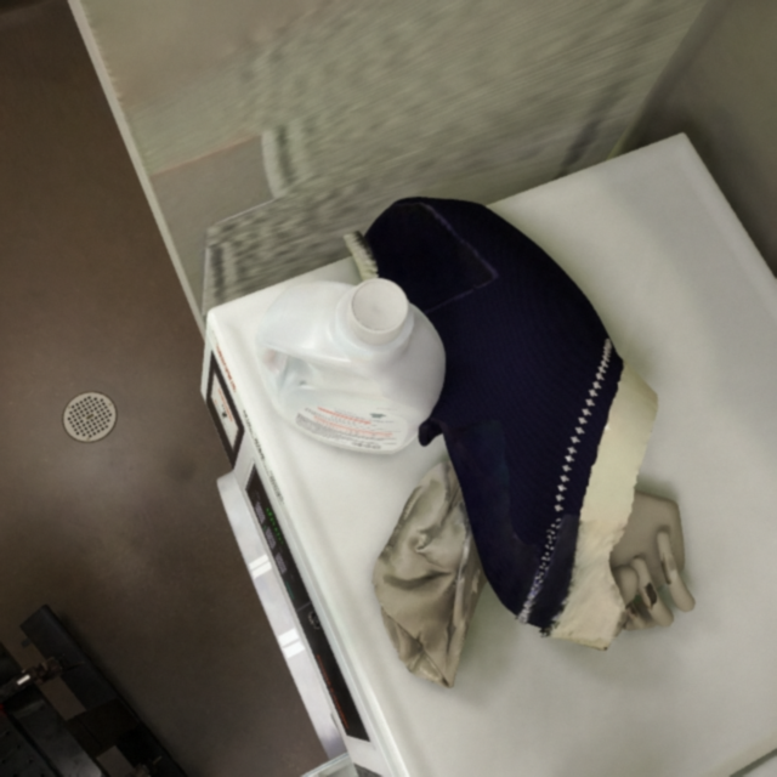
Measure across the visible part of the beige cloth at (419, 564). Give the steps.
Real span: about 11.1 cm
Edge pixels: (381, 552), (483, 586)
Span in the image = sqrt((483 - 381)^2 + (586 - 552)^2) = 108 px
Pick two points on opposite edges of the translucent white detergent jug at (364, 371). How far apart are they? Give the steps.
Real span: about 17.1 cm
Edge pixels: (255, 338), (440, 394)
Span in the image = sqrt((440 - 255)^2 + (394 - 338)^2) = 193 px
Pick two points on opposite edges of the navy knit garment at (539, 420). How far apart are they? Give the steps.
Real span: about 41.6 cm
Edge pixels: (428, 197), (608, 559)
Span in the image = sqrt((608 - 428)^2 + (559 - 197)^2) = 404 px
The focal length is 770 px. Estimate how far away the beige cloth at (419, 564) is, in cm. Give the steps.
Depth = focal length * real span / span in the image = 770 * 11.1 / 108 = 79.1 cm
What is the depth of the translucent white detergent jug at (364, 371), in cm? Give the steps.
Depth = focal length * real span / span in the image = 770 * 17.1 / 193 = 68.2 cm
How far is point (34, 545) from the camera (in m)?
1.855
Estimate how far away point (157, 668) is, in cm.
180.3
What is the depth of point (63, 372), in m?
1.982
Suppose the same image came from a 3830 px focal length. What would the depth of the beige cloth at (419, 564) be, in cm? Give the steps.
Depth = focal length * real span / span in the image = 3830 * 11.1 / 108 = 393.6 cm
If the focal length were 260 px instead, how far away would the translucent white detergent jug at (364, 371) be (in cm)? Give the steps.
Depth = focal length * real span / span in the image = 260 * 17.1 / 193 = 23.0 cm
